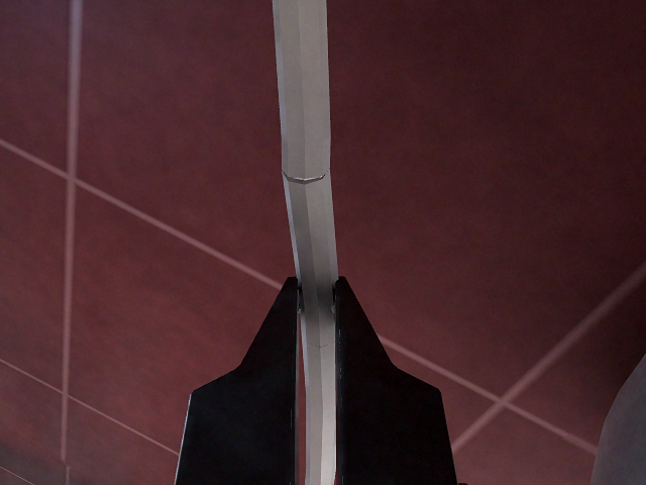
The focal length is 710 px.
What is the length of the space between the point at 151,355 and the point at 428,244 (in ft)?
1.220

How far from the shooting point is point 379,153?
17.83 inches

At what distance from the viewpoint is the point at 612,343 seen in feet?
1.600

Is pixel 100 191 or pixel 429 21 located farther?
pixel 100 191

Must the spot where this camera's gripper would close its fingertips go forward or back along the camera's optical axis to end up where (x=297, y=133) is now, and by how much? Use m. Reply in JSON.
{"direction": "back", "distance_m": 0.028}

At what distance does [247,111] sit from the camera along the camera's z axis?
1.542ft

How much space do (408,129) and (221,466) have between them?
14.71 inches

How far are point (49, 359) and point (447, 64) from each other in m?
0.635

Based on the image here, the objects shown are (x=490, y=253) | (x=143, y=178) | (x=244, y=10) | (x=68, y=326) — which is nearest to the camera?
(x=244, y=10)

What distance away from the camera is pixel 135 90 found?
1.624 ft

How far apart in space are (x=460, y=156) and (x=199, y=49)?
0.178 meters

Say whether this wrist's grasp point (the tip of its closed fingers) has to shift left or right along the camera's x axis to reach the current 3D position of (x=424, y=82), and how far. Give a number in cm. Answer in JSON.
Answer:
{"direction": "right", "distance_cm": 5.9}

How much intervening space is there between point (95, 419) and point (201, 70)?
0.596 m

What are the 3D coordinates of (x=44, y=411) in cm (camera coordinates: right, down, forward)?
(-37.3, 22.7, 94.8)

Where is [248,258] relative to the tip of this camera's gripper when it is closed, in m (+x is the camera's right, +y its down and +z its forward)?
(-0.059, 0.006, 0.450)

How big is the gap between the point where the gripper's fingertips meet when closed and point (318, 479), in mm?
58

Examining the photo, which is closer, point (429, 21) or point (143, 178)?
point (429, 21)

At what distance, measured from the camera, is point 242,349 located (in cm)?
66.6

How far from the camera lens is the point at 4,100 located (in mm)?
554

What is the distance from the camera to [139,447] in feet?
2.984

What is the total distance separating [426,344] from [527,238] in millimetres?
144

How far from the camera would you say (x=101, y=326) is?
737 mm

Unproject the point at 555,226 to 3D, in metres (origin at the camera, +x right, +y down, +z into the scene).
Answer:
(0.145, -0.010, 0.440)

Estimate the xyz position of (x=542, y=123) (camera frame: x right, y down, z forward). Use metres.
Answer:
(0.123, -0.067, 0.397)

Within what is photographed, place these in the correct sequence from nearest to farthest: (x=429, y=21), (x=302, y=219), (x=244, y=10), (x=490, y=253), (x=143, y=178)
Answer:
(x=302, y=219)
(x=429, y=21)
(x=244, y=10)
(x=490, y=253)
(x=143, y=178)

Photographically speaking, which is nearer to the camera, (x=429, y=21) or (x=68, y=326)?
(x=429, y=21)

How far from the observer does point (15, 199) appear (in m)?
0.639
